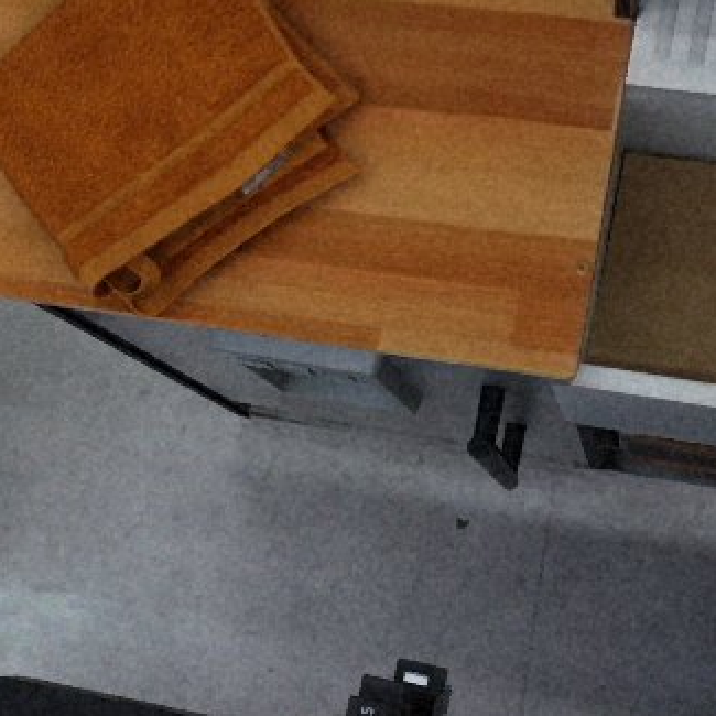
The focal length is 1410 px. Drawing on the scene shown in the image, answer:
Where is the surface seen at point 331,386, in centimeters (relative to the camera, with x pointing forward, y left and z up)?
(101.8, 1.9, -2.1)

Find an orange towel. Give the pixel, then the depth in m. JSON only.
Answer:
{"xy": [166, 91], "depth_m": 0.774}

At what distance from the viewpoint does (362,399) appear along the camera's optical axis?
3.320 feet

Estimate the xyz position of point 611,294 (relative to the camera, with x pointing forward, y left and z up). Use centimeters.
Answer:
(82.9, -14.9, 3.8)

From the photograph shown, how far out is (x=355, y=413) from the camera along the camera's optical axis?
120.2 cm

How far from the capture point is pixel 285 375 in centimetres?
102.3

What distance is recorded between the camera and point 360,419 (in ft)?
4.08

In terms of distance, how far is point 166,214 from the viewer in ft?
2.48

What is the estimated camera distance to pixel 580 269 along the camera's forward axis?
0.73 m

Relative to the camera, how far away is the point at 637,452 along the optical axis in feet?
3.40

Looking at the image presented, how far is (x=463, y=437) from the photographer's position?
122.0 cm
